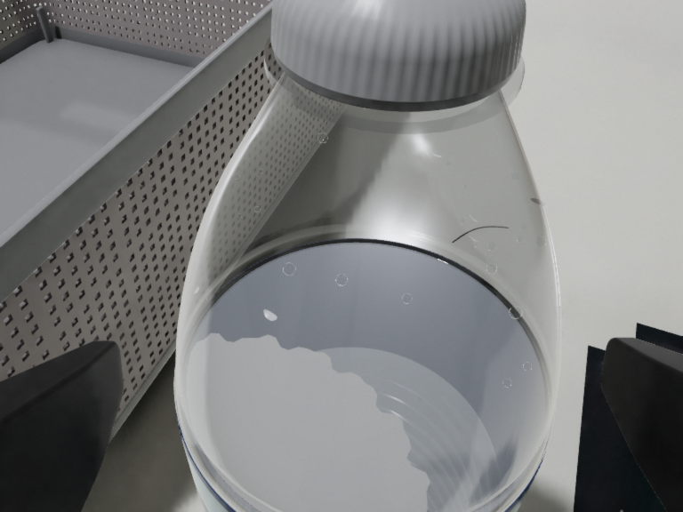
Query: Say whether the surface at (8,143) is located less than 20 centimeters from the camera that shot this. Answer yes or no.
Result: No
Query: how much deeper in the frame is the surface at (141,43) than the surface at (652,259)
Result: About 13.3 centimeters
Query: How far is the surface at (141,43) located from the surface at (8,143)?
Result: About 13.4 centimeters
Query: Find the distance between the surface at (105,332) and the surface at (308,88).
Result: About 17.0 centimeters
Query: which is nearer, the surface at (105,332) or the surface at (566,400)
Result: The surface at (105,332)
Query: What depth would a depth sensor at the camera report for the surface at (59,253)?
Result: About 16.6 centimeters
